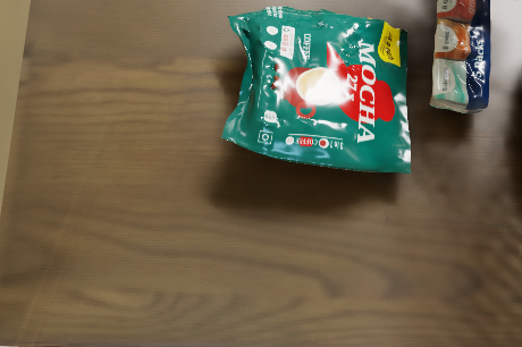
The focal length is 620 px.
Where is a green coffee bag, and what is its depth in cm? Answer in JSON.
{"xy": [306, 116], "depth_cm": 68.4}
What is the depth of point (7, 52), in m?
0.72
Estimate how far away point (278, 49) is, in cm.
70.5
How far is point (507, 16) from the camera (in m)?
0.82
